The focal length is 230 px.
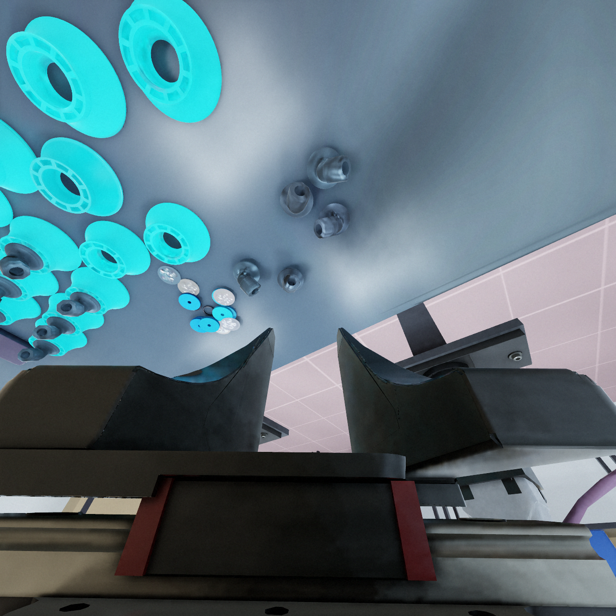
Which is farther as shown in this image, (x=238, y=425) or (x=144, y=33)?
(x=144, y=33)

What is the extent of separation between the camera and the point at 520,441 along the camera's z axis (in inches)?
1.13

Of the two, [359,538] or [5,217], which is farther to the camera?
[5,217]

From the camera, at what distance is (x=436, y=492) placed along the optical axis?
6.5 centimetres

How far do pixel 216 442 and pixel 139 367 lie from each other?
0.133 ft

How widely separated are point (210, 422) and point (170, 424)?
0.019 metres

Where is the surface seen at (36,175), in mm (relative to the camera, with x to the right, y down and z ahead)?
(-216, -106, 186)

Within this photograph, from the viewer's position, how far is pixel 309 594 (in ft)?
0.082

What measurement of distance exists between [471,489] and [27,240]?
489 millimetres

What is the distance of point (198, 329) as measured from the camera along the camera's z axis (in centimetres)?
32.2

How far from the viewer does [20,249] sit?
22.3cm

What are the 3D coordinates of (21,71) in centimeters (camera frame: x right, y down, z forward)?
(-18.1, -15.0, 14.8)

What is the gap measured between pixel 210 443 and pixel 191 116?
8.76 inches

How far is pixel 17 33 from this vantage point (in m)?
0.137

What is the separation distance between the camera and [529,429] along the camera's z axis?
1.15 inches

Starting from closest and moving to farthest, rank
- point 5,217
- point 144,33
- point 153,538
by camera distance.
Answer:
1. point 153,538
2. point 144,33
3. point 5,217

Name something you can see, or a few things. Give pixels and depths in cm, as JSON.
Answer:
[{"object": "dark grey angled fitting", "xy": [248, 273], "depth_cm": 25.1}]

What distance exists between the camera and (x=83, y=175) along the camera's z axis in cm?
18.9
